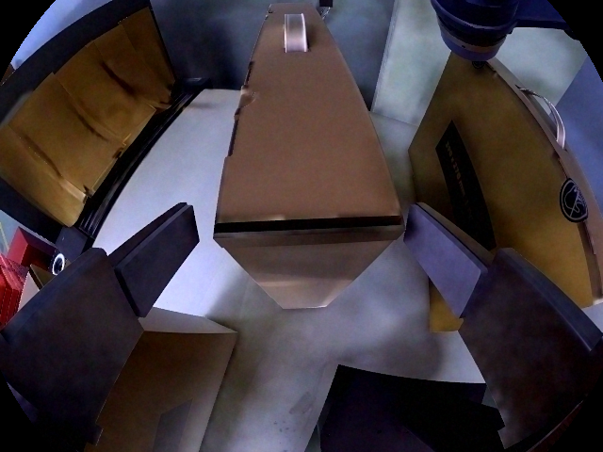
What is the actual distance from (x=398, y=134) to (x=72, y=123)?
846 mm

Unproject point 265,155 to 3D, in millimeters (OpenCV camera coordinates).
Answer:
(-15, -29, 93)

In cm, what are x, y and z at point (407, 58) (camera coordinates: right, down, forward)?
(24.9, -39.3, 40.0)

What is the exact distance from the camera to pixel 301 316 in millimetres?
351

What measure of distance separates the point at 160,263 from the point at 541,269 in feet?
0.918

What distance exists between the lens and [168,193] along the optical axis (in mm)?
458

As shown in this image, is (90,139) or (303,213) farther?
(90,139)

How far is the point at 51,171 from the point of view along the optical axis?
1.016ft

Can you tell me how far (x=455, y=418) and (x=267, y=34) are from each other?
0.710 meters

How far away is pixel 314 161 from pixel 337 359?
334mm

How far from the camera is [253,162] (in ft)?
0.300

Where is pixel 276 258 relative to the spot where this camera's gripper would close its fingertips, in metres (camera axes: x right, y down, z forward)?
(-0.011, 0.016, 0.010)

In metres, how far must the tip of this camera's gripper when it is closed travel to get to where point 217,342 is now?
0.243

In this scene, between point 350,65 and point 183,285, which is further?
point 350,65

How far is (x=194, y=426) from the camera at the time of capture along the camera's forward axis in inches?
8.35

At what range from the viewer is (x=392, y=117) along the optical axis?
570 millimetres

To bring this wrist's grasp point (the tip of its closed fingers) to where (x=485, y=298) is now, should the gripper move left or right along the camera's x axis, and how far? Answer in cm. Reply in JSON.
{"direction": "right", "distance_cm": 4.8}

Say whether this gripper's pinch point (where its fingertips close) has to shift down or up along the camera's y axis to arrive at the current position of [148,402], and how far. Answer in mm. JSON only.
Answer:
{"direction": "down", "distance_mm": 145}

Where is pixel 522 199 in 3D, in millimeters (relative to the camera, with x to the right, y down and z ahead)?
(232, -28, 161)

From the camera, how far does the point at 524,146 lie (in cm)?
15.1

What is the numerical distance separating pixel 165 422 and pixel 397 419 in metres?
0.681

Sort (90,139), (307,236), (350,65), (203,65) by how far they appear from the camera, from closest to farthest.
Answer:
(307,236), (90,139), (350,65), (203,65)

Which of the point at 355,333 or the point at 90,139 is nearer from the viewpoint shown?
the point at 355,333

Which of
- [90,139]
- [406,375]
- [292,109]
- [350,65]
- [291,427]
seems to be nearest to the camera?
[292,109]

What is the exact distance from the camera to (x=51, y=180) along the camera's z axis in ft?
1.032

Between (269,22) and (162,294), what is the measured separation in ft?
1.503

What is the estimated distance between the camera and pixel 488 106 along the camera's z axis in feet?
0.659
